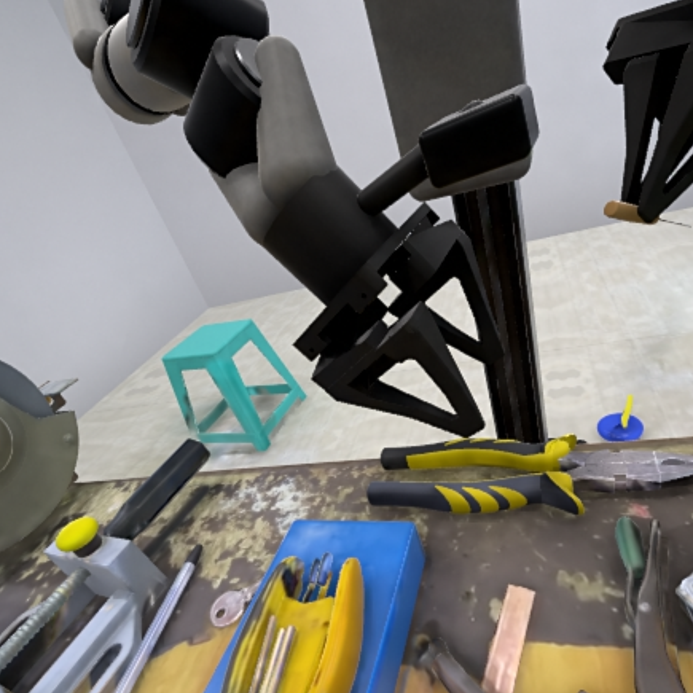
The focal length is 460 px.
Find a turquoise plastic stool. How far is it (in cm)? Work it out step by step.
Pixel: (199, 344)
Opposite edges: (189, 334), (269, 445)
Size in pixels = sqrt((269 - 189)**2 + (445 - 334)**2) = 137 px
Real size ~ 58.1 cm
Distance from the camera = focal length * real size / size in pixels = 460 * 58.1 / 137 = 195.1 cm
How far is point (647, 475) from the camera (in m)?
0.255
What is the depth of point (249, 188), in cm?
23.2
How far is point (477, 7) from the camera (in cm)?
50.7
